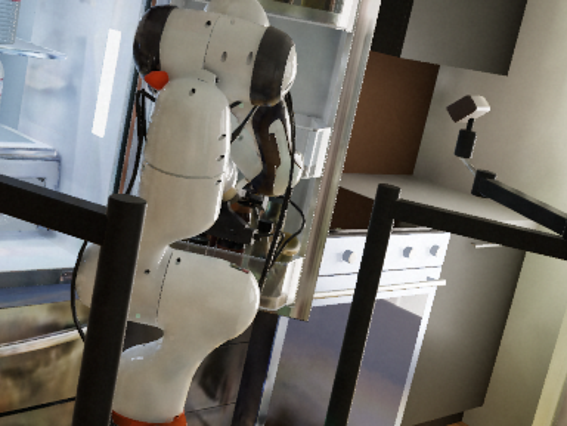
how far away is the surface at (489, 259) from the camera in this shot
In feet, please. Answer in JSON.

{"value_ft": 12.1}

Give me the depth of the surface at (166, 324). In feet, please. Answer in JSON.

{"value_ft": 4.3}

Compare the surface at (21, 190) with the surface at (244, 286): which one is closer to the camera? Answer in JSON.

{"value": "surface at (21, 190)"}

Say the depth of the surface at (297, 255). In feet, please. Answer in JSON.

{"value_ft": 6.6}

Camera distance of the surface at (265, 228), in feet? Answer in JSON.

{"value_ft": 6.3}

